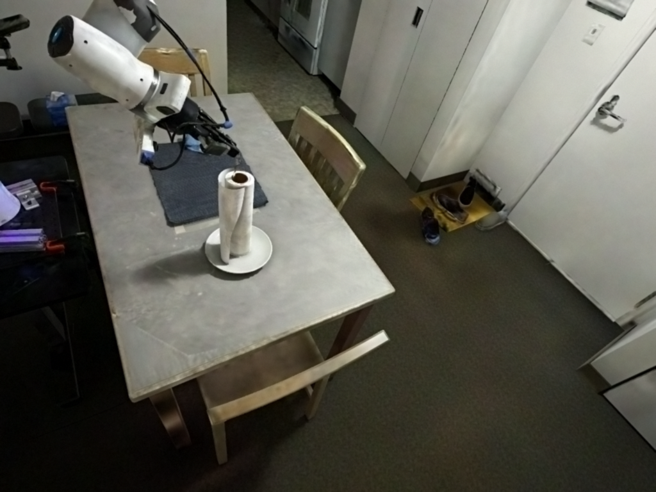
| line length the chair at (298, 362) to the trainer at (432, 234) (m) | 1.45 |
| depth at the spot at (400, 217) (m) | 2.52 |
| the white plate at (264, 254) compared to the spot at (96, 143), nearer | white plate at (264, 254) |
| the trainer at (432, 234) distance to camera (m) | 2.37 |
